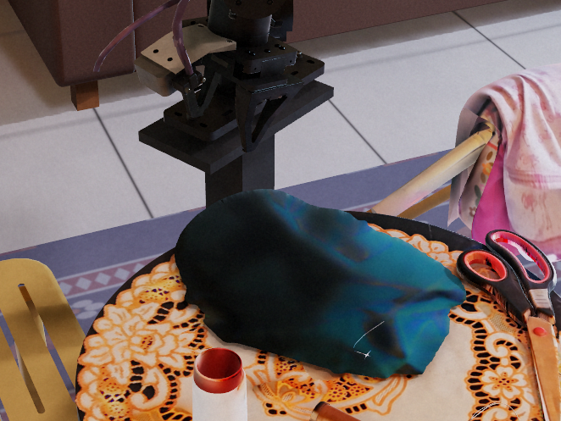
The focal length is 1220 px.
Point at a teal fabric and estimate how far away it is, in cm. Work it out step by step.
Pixel: (292, 296)
Opposite edges: (177, 241), (449, 329)
Size in the image = √((449 - 177)² + (329 - 241)²) = 286 px
Physical size ≈ 26.4 cm
Depth = focal length · physical size / size in the image = 1220 · 26.4 / 286 = 112.6 cm
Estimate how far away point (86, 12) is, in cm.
251.7
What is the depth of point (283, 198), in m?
1.199
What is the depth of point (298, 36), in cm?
278.0
